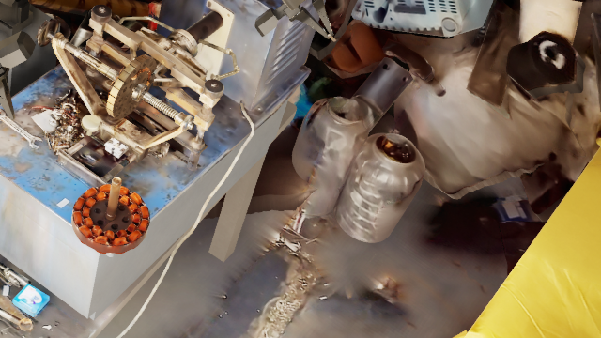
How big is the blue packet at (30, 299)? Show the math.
Actual size ≈ 5.3 cm
Edges: (19, 292), (42, 307)
Apparent size = √((42 − 19)² + (307 − 292)²) = 27 px
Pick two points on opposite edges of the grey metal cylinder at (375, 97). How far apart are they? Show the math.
Actual size ≈ 9.6 cm
Edges: (361, 85), (388, 108)
Apparent size = √((388 − 361)² + (108 − 85)²) = 35 px
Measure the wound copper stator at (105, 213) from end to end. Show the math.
Actual size ≈ 13.4 cm
Edges: (84, 192), (137, 245)
Apparent size = √((137 − 84)² + (245 − 192)²) = 75 px
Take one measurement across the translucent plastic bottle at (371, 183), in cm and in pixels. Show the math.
Actual size ≈ 18.5 cm
Edges: (349, 172), (410, 202)
Apparent size = √((410 − 349)² + (202 − 172)²) = 68 px
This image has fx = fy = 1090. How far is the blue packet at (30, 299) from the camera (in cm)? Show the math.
Distance from the camera = focal length × actual size / apparent size = 1090 × 5.3 / 27 = 214.0 cm
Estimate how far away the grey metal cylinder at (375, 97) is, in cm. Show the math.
Distance from the camera = focal length × actual size / apparent size = 1090 × 9.6 / 35 = 299.0 cm
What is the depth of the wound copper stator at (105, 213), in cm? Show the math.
Distance from the camera = focal length × actual size / apparent size = 1090 × 13.4 / 75 = 194.7 cm
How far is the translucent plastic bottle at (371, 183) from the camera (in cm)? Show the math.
Distance from the camera = focal length × actual size / apparent size = 1090 × 18.5 / 68 = 296.5 cm
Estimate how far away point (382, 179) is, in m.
2.904
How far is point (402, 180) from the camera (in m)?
2.905
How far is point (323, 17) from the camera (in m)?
1.863
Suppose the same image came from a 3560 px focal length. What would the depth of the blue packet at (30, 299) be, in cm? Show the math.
Distance from the camera = focal length × actual size / apparent size = 3560 × 5.3 / 27 = 698.8 cm
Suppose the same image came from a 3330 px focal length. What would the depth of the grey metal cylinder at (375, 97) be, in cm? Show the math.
Distance from the camera = focal length × actual size / apparent size = 3330 × 9.6 / 35 = 913.4 cm
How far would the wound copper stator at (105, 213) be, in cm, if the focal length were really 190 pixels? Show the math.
Distance from the camera = focal length × actual size / apparent size = 190 × 13.4 / 75 = 33.9 cm
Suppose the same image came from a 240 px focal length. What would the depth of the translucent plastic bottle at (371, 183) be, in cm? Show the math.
Distance from the camera = focal length × actual size / apparent size = 240 × 18.5 / 68 = 65.3 cm
